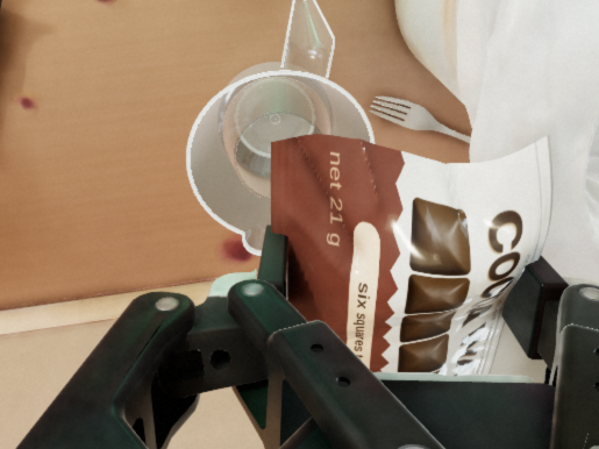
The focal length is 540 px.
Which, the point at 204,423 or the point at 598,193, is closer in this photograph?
the point at 598,193

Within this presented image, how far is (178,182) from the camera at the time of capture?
51.5cm

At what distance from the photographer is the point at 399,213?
145 millimetres

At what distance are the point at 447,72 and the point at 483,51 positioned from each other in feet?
0.285

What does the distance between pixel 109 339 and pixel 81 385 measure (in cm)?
1.3

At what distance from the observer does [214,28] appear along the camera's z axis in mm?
458

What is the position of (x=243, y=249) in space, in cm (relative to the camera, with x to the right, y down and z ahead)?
(-5.7, 2.6, 55.2)

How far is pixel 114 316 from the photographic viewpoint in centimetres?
52.6

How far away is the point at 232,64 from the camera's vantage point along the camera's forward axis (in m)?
0.472

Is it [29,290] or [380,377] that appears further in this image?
[29,290]

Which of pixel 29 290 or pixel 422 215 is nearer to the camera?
pixel 422 215

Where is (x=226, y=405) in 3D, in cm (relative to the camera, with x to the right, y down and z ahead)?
(-5.7, 14.0, 41.8)

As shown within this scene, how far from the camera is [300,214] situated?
149 millimetres

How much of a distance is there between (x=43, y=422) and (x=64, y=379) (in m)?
0.425

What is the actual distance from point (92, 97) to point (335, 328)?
40.1 centimetres

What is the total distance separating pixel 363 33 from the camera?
0.470 m

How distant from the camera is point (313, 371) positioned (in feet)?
0.285
